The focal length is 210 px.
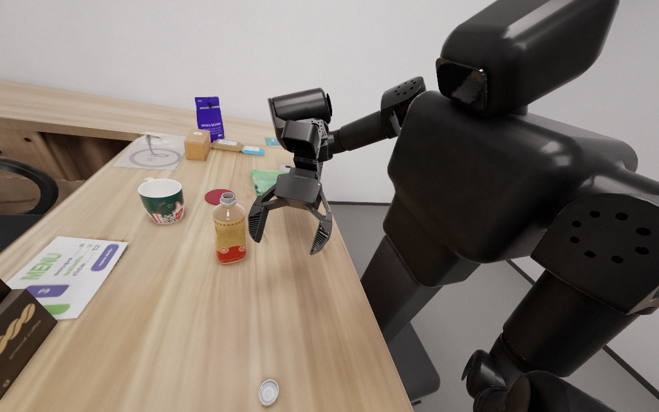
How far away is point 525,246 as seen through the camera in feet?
1.093

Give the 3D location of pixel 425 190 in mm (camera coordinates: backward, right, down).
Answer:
(-424, 195, -31)

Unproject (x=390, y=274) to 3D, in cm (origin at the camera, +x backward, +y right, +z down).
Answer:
(-59.2, 17.2, 19.4)

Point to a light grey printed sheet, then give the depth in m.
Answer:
(147, 156), 0.802 m

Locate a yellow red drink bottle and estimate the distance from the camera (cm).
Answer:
[226, 219], 44.1 cm

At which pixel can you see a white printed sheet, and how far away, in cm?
[57,268], 42.0 cm

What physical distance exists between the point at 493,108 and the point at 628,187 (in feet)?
0.538

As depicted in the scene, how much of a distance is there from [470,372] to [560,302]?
0.650 ft

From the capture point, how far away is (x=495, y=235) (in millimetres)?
312

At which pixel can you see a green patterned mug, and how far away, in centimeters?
(163,201), 52.3 centimeters

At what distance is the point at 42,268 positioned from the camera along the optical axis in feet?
1.359

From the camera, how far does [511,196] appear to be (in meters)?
0.281

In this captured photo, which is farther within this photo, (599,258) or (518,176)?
(518,176)

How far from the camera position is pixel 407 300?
558mm

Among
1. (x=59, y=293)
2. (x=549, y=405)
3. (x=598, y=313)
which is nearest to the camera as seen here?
(x=549, y=405)

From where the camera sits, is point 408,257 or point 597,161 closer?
point 597,161

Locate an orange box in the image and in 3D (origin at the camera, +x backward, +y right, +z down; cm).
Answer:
[201, 147], at (-83.2, -51.1, -23.2)

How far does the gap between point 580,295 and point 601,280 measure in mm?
57

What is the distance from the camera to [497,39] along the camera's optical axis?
0.821 feet

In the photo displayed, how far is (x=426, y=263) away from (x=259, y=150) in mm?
884

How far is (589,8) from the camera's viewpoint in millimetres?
225

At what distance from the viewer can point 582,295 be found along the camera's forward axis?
252mm
